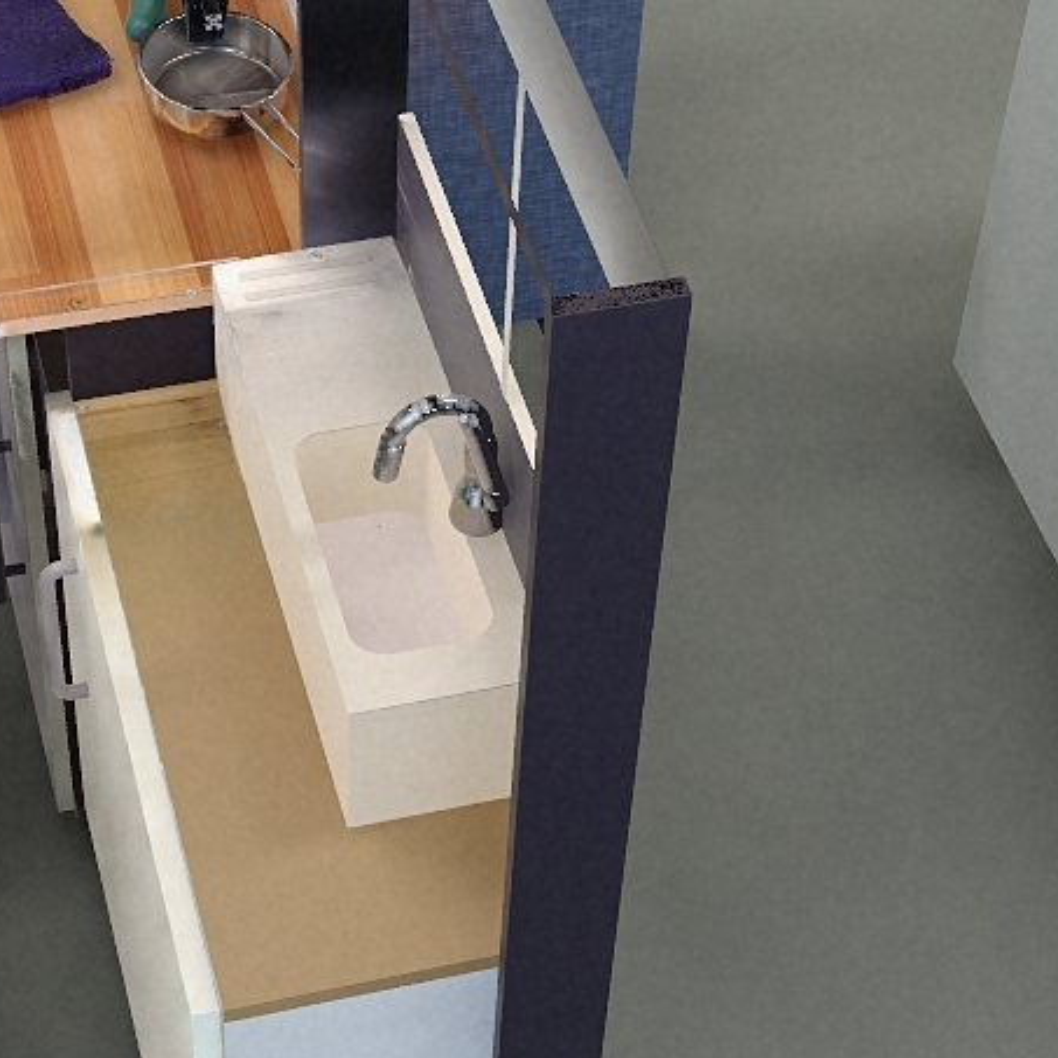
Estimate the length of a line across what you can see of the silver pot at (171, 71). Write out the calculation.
Real span ~ 9.7 cm
Opposite edges: (138, 49), (284, 96)
Apparent span = sqrt((284 - 138)**2 + (96 - 49)**2) = 153 px
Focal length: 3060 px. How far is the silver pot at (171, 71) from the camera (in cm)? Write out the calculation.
Depth = focal length * real span / apparent span = 3060 * 9.7 / 153 = 194.0 cm
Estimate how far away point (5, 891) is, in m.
2.157
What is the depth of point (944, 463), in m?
2.471
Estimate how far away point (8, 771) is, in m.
2.227
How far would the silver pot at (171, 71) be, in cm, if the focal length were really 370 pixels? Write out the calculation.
Depth = focal length * real span / apparent span = 370 * 9.7 / 153 = 23.5 cm
